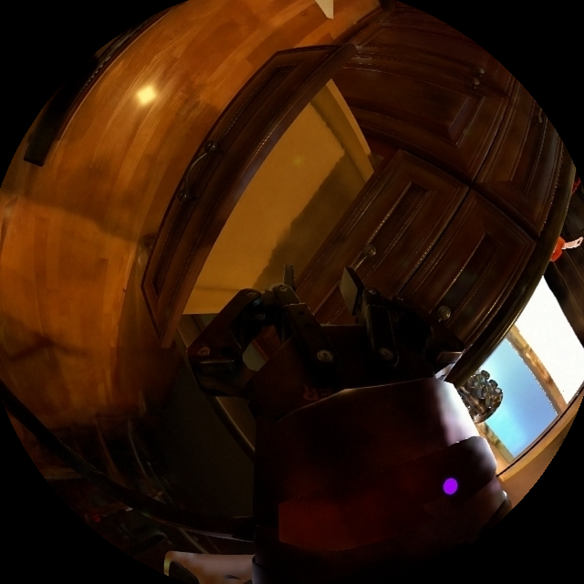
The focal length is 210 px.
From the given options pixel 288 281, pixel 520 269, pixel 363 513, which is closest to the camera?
pixel 363 513

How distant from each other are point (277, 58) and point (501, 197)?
17.20 inches

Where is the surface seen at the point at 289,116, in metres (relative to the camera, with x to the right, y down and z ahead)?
(-0.002, -0.191, 0.177)

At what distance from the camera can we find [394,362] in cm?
7.4

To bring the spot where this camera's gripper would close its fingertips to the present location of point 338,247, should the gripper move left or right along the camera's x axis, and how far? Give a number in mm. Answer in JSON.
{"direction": "right", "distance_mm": 68}

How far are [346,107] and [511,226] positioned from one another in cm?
34.6

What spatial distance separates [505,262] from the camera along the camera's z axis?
0.736ft

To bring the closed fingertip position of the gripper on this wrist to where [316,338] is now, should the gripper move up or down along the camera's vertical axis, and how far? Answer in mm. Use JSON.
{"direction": "down", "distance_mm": 32}

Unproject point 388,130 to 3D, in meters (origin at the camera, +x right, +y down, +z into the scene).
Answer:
(0.206, -0.345, 0.333)

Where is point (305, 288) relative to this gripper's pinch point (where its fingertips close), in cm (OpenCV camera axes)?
(0.7, 0.6, 26.0)

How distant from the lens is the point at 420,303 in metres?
0.311

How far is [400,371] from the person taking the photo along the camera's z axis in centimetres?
7.6

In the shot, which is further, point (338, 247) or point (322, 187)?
point (322, 187)

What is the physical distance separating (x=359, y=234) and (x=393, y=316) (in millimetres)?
281

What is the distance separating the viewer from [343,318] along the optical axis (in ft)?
1.267

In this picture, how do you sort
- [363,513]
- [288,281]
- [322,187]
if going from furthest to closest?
1. [322,187]
2. [288,281]
3. [363,513]

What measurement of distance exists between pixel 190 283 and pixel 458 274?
40.5 centimetres

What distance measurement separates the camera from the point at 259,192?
35.6 centimetres

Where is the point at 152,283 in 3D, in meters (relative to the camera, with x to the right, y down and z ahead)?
(-0.237, -0.015, 0.311)

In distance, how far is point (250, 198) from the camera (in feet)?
1.155

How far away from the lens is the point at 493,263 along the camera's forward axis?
0.238 metres

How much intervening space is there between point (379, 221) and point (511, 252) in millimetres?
256

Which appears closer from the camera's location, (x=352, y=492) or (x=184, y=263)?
(x=352, y=492)

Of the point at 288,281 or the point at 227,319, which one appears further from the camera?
the point at 288,281

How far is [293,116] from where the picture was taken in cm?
18.0

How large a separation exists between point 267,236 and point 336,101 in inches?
12.03

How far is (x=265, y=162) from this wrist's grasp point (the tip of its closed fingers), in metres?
0.261
